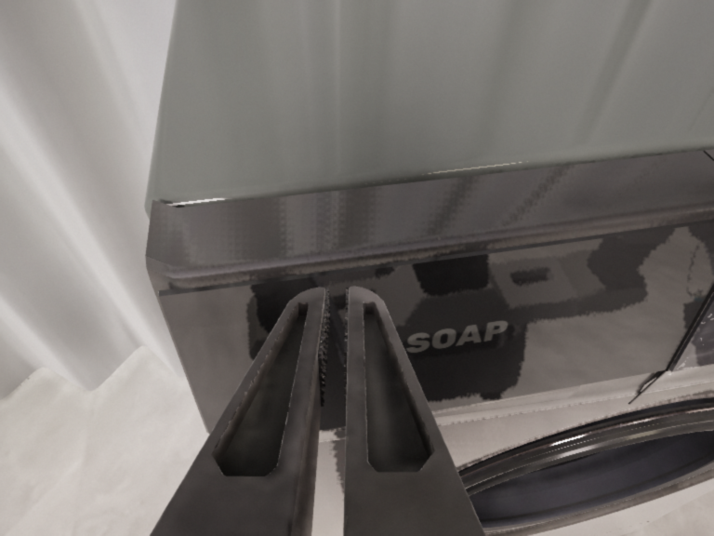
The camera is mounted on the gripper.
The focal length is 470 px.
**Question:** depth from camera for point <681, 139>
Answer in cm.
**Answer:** It's roughly 19.7 cm from the lens.

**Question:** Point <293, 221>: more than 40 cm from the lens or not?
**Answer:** No.

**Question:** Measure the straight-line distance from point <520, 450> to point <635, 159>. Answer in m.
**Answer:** Best guess: 0.245 m.

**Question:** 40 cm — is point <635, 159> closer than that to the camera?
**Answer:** Yes.

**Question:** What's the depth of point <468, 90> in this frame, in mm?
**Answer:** About 220 mm from the camera.

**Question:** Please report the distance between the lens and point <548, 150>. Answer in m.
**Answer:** Somewhere near 0.190 m.

